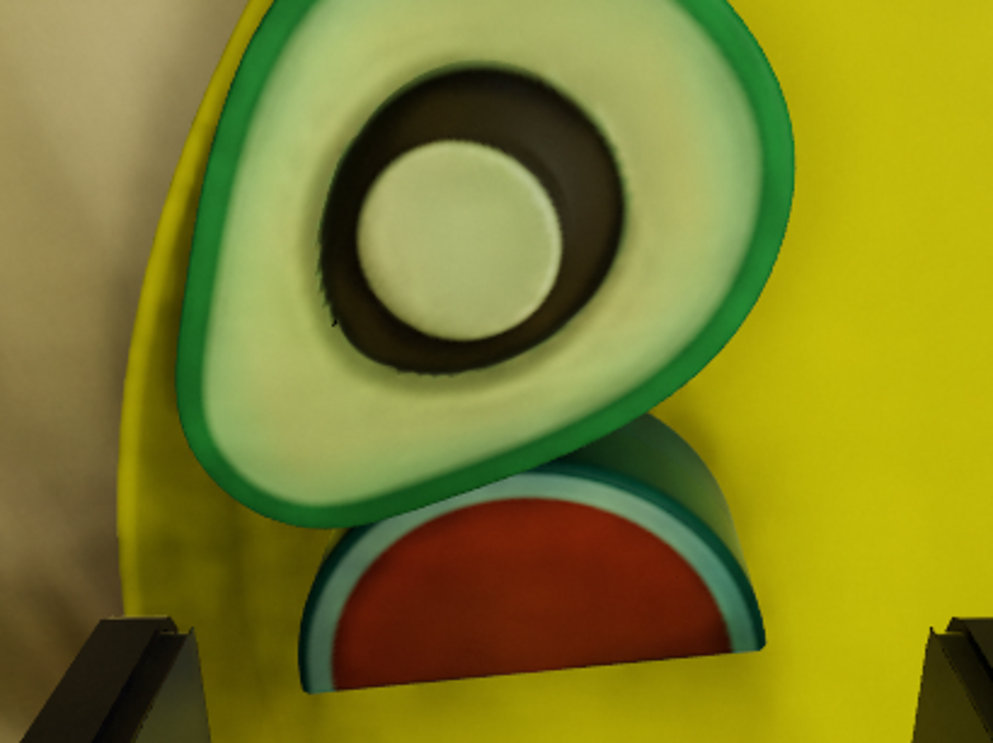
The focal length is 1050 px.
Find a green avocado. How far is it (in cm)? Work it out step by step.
Pixel: (538, 146)
Opposite edges: (179, 327), (757, 38)
Apparent span = √((757 − 179)² + (327 − 38)²) = 646 px
Real span ≈ 5.8 cm
Depth = focal length × real span ÷ apparent span = 1050 × 5.8 ÷ 646 = 9.4 cm
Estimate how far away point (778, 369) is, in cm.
12.5
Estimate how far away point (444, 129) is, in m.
0.086
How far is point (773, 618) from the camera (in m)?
0.137
